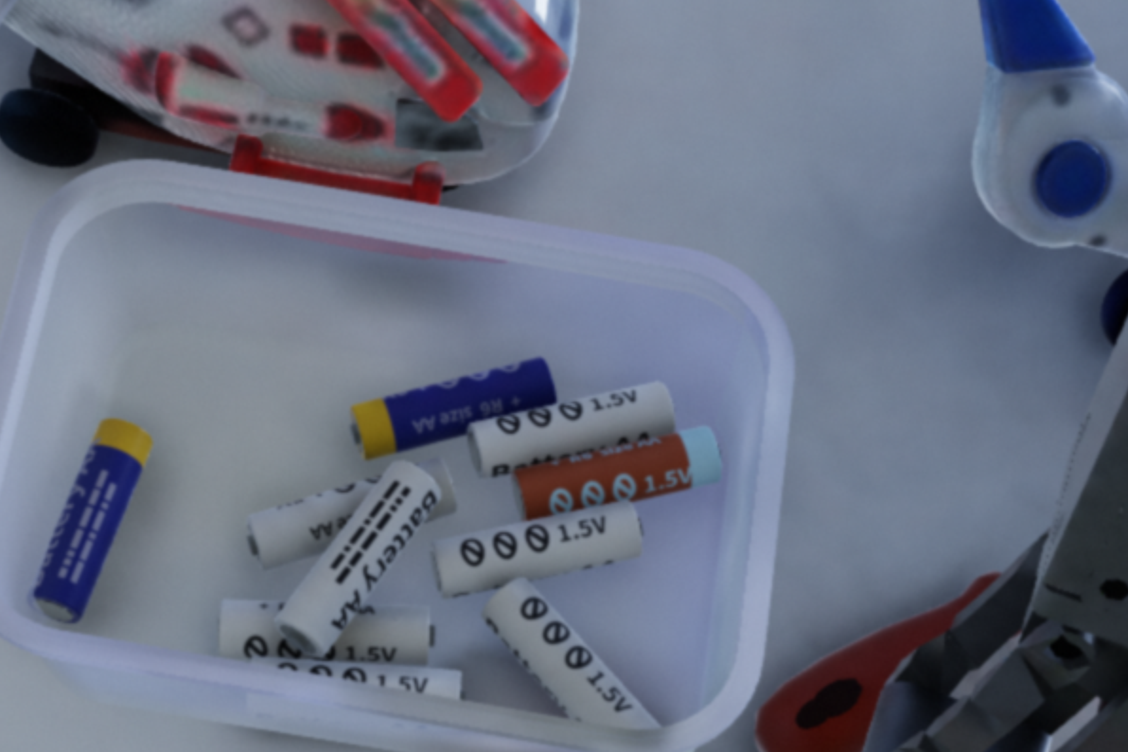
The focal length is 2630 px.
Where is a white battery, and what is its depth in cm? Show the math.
Pixel: (616, 427)
Edges: (469, 453), (673, 407)
Apparent size = √((673 − 469)² + (453 − 407)²) = 209 px
Real size ≈ 5.1 cm
Depth = focal length × real size / apparent size = 2630 × 5.1 / 209 = 64.2 cm
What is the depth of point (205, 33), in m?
0.617
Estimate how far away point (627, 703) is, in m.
0.600
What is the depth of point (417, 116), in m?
0.622
